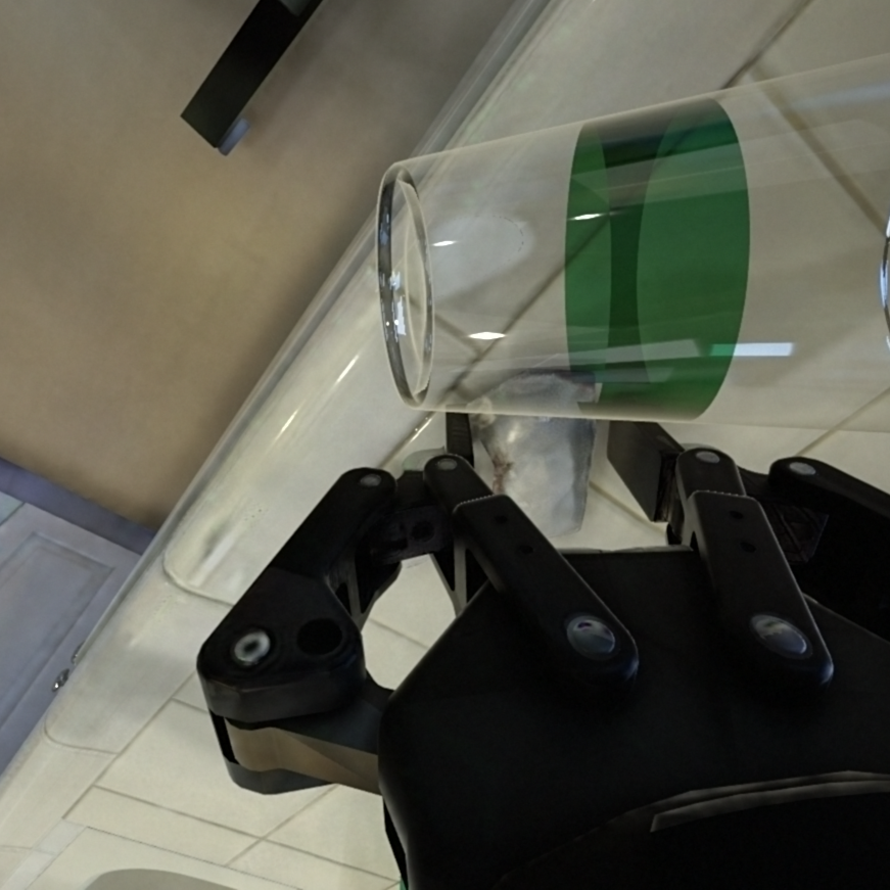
<question>Point (83, 696), relative to the gripper: left side or right side?</question>
<answer>Left.</answer>
<question>Teleop check — nudging the hand 30 mm forward, would it still be short of point (83, 696)? (yes/no)</question>
<answer>No.</answer>
<question>For alignment with point (248, 566), what lateral step should the arm take?</question>
<answer>Left: 109 mm.</answer>
<question>Is point (96, 840) less than 200 mm away from the gripper tips or not? (yes/no)</question>
<answer>No.</answer>
<question>need the TCP aimed at point (83, 696), camera frame up or down?</question>
<answer>Down.</answer>
